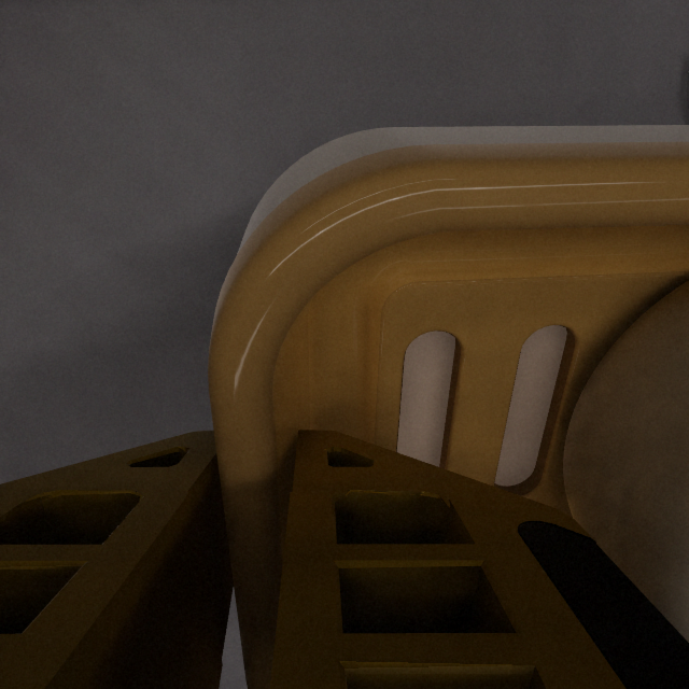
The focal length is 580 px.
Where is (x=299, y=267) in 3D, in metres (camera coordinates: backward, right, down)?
(-0.049, -0.004, -0.007)

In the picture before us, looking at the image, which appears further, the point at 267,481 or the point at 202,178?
the point at 202,178

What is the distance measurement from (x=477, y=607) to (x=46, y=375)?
0.162 m

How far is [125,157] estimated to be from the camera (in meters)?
0.145

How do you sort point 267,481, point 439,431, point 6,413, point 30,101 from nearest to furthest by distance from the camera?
point 267,481 → point 439,431 → point 30,101 → point 6,413

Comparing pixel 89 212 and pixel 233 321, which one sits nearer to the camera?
pixel 233 321

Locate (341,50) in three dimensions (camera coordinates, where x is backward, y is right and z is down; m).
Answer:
(-0.140, -0.001, -0.072)

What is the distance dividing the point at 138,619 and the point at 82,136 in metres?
0.130

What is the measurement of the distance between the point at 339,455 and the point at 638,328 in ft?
0.153

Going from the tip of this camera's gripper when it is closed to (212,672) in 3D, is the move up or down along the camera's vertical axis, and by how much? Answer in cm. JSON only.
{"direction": "down", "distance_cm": 2.1}

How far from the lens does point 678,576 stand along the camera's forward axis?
6.7cm

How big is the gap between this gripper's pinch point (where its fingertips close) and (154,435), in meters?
0.122

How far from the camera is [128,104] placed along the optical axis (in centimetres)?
13.9

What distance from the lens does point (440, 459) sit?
3.94 inches

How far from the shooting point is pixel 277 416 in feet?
0.203

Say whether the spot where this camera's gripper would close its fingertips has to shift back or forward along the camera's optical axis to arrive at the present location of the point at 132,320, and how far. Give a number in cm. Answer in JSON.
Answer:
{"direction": "forward", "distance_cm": 8.7}

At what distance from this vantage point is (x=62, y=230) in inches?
5.98

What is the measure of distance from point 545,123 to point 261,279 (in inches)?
5.35

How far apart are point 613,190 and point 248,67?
4.51 inches

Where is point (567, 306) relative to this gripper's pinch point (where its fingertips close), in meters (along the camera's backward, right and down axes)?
(-0.003, 0.043, -0.022)

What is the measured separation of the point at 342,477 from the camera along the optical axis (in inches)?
2.34

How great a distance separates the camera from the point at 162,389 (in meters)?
0.181

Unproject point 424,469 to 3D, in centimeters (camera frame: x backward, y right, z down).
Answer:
(-6.1, 0.9, 1.3)

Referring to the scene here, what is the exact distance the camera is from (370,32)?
0.139m

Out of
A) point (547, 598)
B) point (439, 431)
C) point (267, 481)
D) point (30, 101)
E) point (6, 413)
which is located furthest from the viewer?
point (6, 413)

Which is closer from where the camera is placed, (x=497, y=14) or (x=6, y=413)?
(x=497, y=14)
